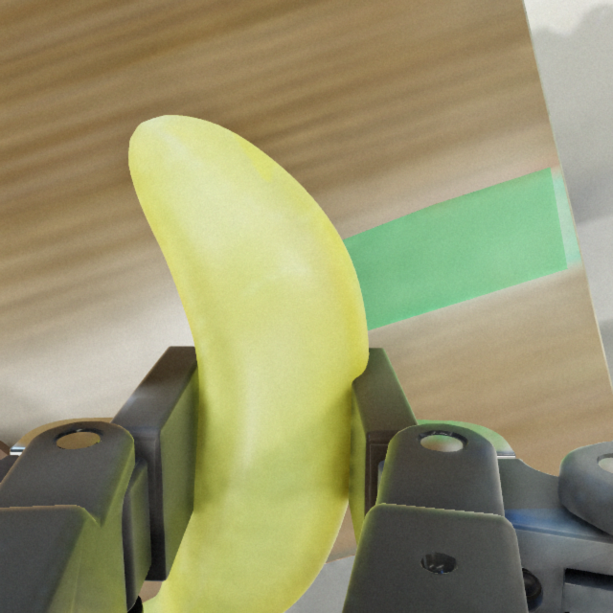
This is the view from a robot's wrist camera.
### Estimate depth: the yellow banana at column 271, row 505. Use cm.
It's roughly 10.6 centimetres from the lens.

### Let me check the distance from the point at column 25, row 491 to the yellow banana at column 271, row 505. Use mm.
Estimated: 45 millimetres.

